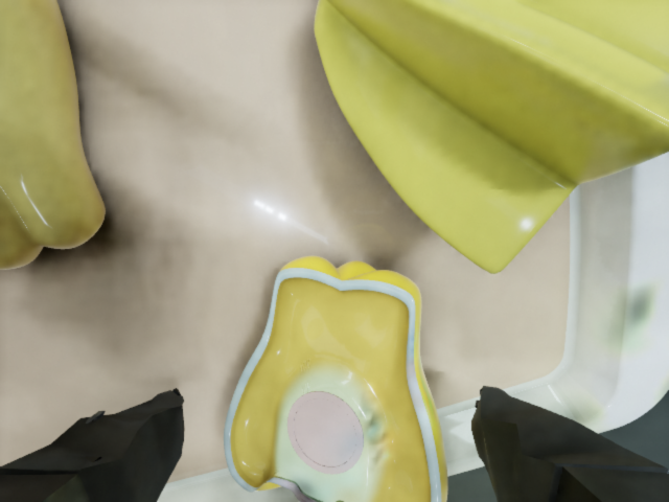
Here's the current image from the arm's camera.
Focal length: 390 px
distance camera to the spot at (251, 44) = 7.4 cm
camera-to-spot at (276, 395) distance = 8.8 cm
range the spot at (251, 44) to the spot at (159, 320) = 6.5 cm
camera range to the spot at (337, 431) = 7.9 cm
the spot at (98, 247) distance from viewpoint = 8.7 cm
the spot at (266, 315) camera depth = 9.6 cm
